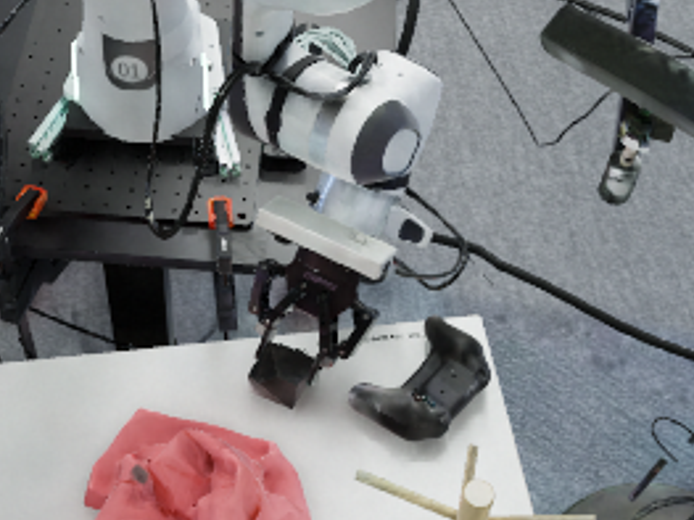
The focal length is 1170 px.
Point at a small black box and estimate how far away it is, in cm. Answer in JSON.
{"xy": [283, 373], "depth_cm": 122.7}
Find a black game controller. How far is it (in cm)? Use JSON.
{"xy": [428, 407], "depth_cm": 122.3}
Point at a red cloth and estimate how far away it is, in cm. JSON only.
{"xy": [172, 489], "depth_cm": 109.8}
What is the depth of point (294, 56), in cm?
110.9
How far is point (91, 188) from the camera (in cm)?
133.2
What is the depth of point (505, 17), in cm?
280.3
